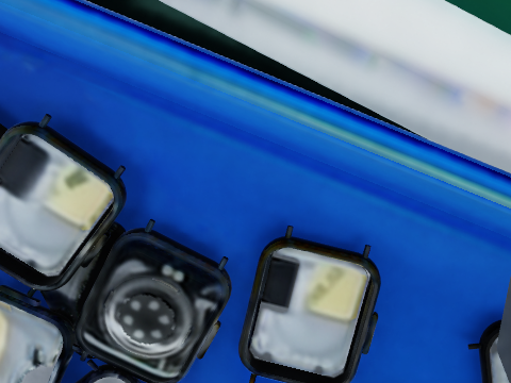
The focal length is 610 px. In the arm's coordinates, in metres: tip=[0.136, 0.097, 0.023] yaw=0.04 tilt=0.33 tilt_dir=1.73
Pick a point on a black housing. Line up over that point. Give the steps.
Black housing: pixel (333, 317)
Going straight down, the gripper lands at: (288, 179)
Error right in the image ≈ 0.013 m
Error up in the image ≈ -0.041 m
Image right, in the arm's axes = (cos(yaw), sin(yaw)) = (cos(0.04), sin(0.04)) = (0.999, 0.040)
Image up, in the arm's axes = (-sin(yaw), cos(yaw)) = (-0.040, 0.999)
Move = error right × image right + error up × image up = 0.013 × (0.999, 0.040) + (-0.041) × (-0.040, 0.999) = (0.015, -0.040) m
Goal = tip + move = (0.136, 0.097) + (0.015, -0.040) = (0.151, 0.057) m
Distance to move = √(0.015² + (-0.040)²) = 0.043 m
Lined up already (within 0.02 m)? 0.043 ≥ 0.02, so no
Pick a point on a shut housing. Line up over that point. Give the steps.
Shut housing: pixel (165, 299)
Going straight down, the gripper lands at: (288, 179)
Error right in the image ≈ -0.033 m
Error up in the image ≈ -0.031 m
Image right, in the arm's axes = (cos(yaw), sin(yaw)) = (cos(0.04), sin(0.04)) = (0.999, 0.040)
Image up, in the arm's axes = (-sin(yaw), cos(yaw)) = (-0.040, 0.999)
Move = error right × image right + error up × image up = -0.033 × (0.999, 0.040) + (-0.031) × (-0.040, 0.999) = (-0.032, -0.032) m
Goal = tip + move = (0.136, 0.097) + (-0.032, -0.032) = (0.104, 0.065) m
Distance to move = √((-0.032)² + (-0.032)²) = 0.045 m
Lined up already (within 0.02 m)? 0.045 ≥ 0.02, so no
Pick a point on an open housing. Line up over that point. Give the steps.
Open housing: pixel (53, 211)
Going straight down, the gripper lands at: (288, 179)
Error right in the image ≈ -0.065 m
Error up in the image ≈ -0.007 m
Image right, in the arm's axes = (cos(yaw), sin(yaw)) = (cos(0.04), sin(0.04)) = (0.999, 0.040)
Image up, in the arm's axes = (-sin(yaw), cos(yaw)) = (-0.040, 0.999)
Move = error right × image right + error up × image up = -0.065 × (0.999, 0.040) + (-0.007) × (-0.040, 0.999) = (-0.065, -0.010) m
Goal = tip + move = (0.136, 0.097) + (-0.065, -0.010) = (0.071, 0.087) m
Distance to move = √((-0.065)² + (-0.010)²) = 0.066 m
Lined up already (within 0.02 m)? 0.066 ≥ 0.02, so no
